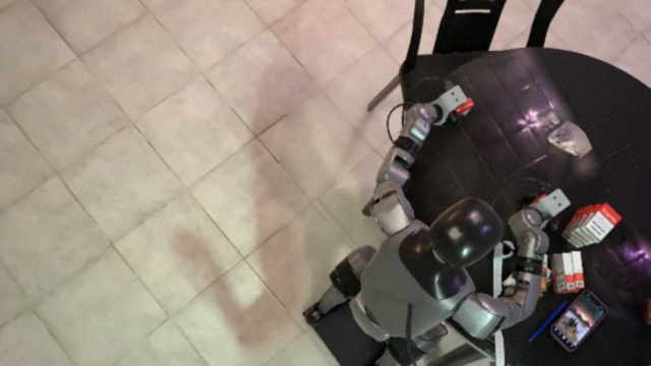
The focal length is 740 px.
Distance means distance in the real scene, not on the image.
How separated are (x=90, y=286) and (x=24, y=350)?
28.0cm

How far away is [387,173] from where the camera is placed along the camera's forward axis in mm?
1741

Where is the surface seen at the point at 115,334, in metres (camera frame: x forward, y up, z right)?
(2.447, -0.500, -0.691)

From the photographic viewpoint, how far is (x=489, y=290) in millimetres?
1901

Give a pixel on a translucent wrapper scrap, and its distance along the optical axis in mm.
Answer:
(565, 135), 2058 mm

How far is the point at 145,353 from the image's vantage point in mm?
2442

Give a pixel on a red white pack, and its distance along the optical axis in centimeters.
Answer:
(579,282), 183.3 centimeters

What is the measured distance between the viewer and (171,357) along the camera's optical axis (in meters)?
2.450

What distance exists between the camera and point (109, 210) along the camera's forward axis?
2.580m

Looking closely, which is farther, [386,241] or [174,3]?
[174,3]

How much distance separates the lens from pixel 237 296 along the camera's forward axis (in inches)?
100.36

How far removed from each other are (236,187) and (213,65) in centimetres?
49.7

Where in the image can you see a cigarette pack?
(609, 220)

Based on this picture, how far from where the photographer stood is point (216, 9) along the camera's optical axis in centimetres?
290.7

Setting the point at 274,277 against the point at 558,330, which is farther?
the point at 274,277

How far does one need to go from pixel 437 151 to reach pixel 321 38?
1.101 m

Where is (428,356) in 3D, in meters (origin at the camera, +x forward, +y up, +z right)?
(2.580, -0.601, 0.358)

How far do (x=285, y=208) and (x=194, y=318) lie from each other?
50.0cm

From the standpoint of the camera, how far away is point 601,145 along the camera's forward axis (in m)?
2.073

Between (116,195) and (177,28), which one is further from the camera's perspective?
(177,28)

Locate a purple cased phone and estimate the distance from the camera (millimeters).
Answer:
[590,315], 1903 millimeters
